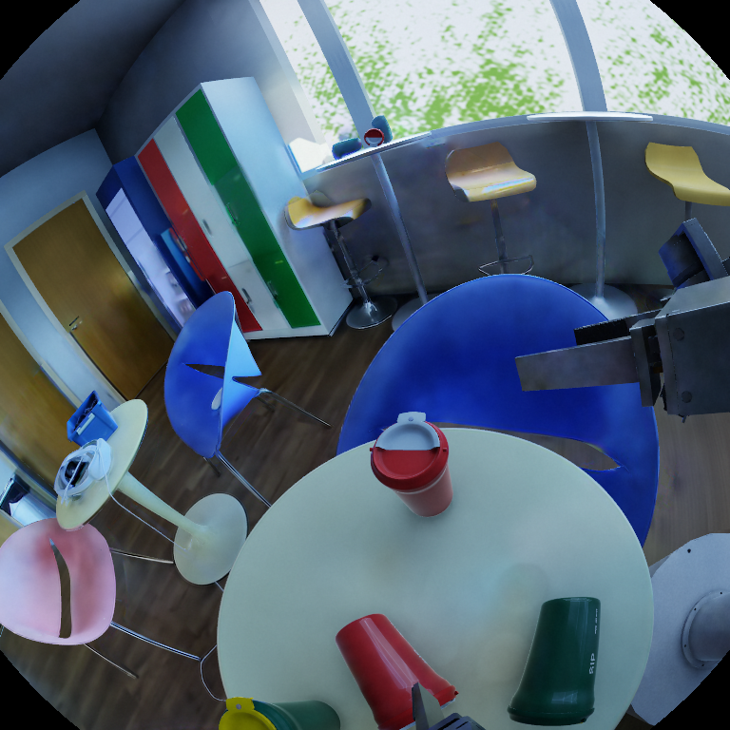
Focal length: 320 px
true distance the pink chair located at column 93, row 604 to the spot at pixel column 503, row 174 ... 2552 mm.
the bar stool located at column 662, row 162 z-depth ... 850 mm.
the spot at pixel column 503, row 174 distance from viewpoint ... 1223 mm.
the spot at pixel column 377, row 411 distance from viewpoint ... 668 mm.
